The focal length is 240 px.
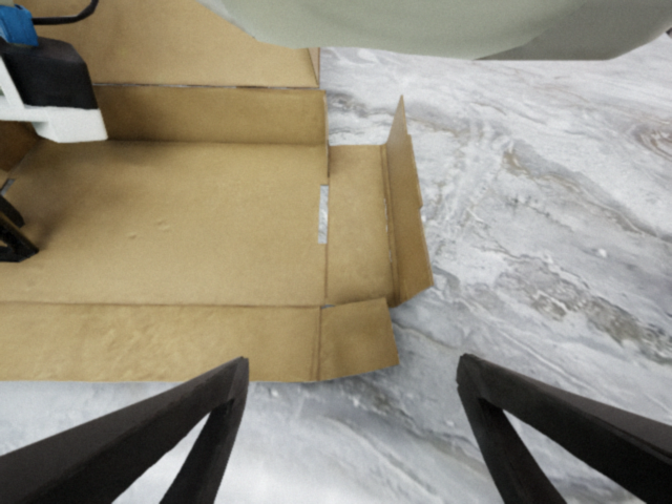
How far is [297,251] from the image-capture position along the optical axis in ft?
0.59

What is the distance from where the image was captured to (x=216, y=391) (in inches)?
2.53

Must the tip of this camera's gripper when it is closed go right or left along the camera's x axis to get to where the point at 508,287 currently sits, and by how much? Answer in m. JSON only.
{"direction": "right", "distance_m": 0.120}

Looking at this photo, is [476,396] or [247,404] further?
[247,404]

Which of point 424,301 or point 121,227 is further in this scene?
point 121,227

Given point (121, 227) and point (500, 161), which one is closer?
point (121, 227)

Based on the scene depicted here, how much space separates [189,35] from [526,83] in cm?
35.4

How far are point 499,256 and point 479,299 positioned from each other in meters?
0.04

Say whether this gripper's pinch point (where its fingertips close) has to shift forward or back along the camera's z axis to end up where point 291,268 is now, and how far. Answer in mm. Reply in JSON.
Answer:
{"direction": "forward", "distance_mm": 87}

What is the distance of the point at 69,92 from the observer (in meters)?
0.14

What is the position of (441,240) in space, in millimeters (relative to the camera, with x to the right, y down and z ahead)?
(84, -9, 189)

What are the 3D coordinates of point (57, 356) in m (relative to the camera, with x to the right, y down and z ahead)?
(-0.162, 0.061, 0.138)

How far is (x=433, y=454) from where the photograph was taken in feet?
0.43

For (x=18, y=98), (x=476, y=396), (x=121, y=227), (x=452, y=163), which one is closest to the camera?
(x=476, y=396)

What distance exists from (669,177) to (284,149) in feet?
1.18

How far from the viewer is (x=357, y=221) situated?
194 mm

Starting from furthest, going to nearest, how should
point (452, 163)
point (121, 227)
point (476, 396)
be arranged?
point (452, 163)
point (121, 227)
point (476, 396)

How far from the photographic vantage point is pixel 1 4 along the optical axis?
0.362 ft

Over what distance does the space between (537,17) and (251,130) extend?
9.57 inches

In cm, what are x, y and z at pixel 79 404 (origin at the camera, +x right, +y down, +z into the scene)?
(-15.0, 8.9, 13.9)

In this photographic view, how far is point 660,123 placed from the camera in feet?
0.83

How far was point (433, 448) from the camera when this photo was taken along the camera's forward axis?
0.13m

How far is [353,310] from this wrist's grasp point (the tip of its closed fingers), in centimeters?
6.1

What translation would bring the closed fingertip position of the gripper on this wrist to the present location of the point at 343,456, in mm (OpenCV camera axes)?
(-2, 68, 42)

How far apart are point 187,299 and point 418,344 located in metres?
0.16

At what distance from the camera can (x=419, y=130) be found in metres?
0.24

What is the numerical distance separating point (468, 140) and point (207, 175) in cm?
25.3
